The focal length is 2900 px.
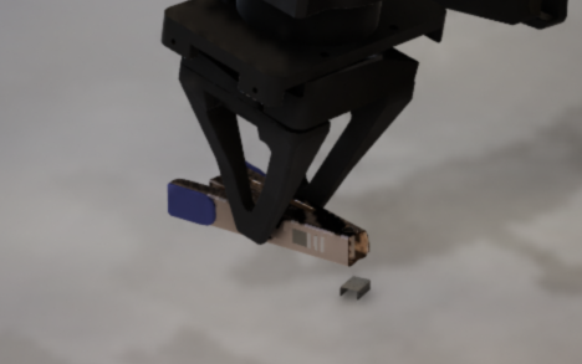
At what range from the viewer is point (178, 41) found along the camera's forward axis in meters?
1.126

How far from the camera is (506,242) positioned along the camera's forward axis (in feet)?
4.354

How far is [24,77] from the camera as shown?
1514mm

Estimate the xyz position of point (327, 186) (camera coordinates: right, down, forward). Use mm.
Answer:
(15, 2, 1186)

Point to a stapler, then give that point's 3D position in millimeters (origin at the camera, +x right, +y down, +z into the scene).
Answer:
(292,234), at (1, 21, 1176)

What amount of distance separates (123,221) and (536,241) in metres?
0.191

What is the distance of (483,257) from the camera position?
131.2 centimetres

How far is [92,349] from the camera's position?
4.013ft

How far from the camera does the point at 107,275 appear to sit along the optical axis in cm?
129.1

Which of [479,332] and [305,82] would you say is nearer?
[305,82]

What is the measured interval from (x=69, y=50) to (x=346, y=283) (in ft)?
1.093

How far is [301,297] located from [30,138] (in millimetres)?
225

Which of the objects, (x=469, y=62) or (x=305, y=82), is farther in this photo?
(x=469, y=62)

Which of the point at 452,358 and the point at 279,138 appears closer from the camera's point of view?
the point at 279,138

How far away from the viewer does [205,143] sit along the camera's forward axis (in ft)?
4.703

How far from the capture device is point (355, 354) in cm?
122.1

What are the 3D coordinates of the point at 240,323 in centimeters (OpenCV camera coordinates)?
(-2.2, 6.1, 124.7)

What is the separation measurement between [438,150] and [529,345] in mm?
217
